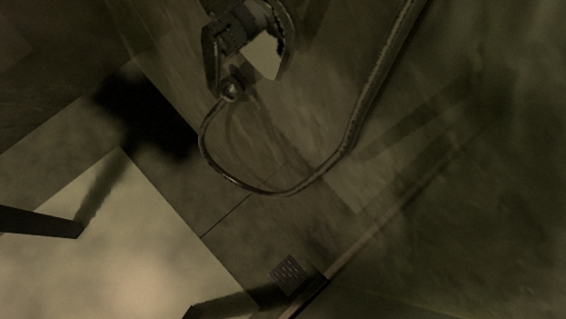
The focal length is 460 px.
pixel (x=261, y=165) depth value: 1.10 metres
greater camera distance (the shower hose wall outlet seen at (x=231, y=88), pixel (x=364, y=269)): pixel (x=364, y=269)
farther from viewpoint pixel (x=144, y=22) vs pixel (x=104, y=192): pixel (x=104, y=192)
depth of pixel (x=125, y=129): 1.57 metres
measured distance pixel (x=258, y=264) to the shower hose wall outlet seen at (x=231, y=88): 0.93 metres
distance from camera to pixel (x=166, y=236): 1.50 metres
line length pixel (x=125, y=129) to pixel (x=364, y=269): 0.98 metres
